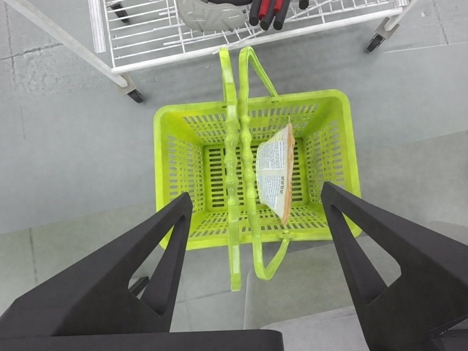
The snack rack at pixel (23, 7) is located 16.7 in from the end effector's fingertips.
The snack bag at pixel (279, 185) is located 7.3 in from the end effector's fingertips.
The lime green basket at pixel (335, 109) is located 11.2 in from the end effector's fingertips.
The point at (315, 283) is located 9.7 in from the end effector's fingertips.
The point at (268, 296) is located 9.2 in from the end effector's fingertips.
